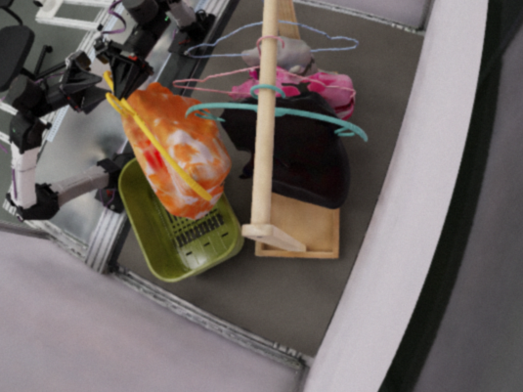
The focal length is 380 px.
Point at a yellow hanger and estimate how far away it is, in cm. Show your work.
Position in the image: (189, 182)
Edge pixels: (109, 92), (211, 198)
Size in the image = sqrt((211 - 109)**2 + (198 - 92)**2) = 147 px
Physical size ~ 27.4 cm
Depth = focal length * physical size / size in the image = 380 * 27.4 / 147 = 70.8 cm
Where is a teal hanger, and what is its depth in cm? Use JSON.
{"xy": [354, 128], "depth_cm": 70.9}
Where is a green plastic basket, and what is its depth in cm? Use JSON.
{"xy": [150, 234], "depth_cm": 109.2}
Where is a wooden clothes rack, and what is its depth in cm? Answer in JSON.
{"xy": [303, 224], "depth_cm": 110.5}
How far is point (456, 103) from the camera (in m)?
0.239
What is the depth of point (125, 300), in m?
1.061
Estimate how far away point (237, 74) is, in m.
1.294
